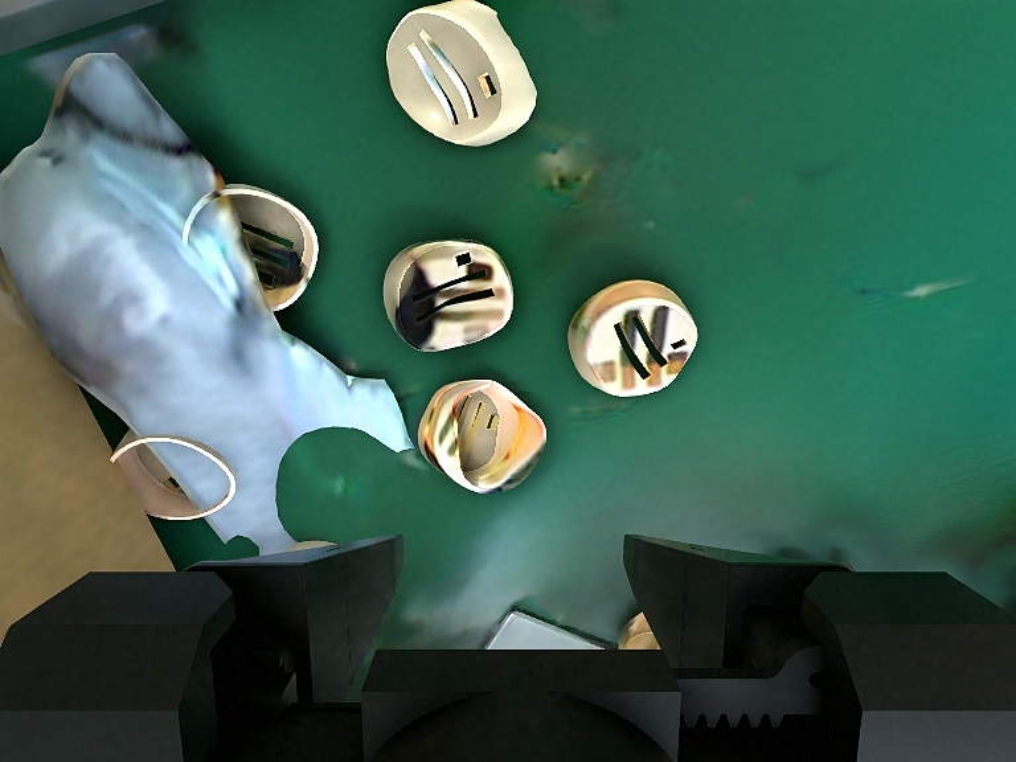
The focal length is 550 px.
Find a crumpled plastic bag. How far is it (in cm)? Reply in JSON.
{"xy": [139, 282], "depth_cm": 22.7}
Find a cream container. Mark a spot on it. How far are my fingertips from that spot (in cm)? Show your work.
Where the fingertips would meet: at (513, 545), depth ≈ 19.1 cm
Cream container: at (602, 343), depth ≈ 26.2 cm
Forward = object depth - fingertip depth = 26.2 - 19.1 = 7.1 cm
Right of the fingertips ≈ 4.3 cm
Down from the fingertips ≈ -7.4 cm
Distance = sqrt(forward^2 + right^2 + down^2) = sqrt(7.1^2 + 4.3^2 + (-7.4)^2) = 11.1 cm
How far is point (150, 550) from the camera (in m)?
0.28
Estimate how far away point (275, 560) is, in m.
0.12
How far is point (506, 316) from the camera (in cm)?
26.6
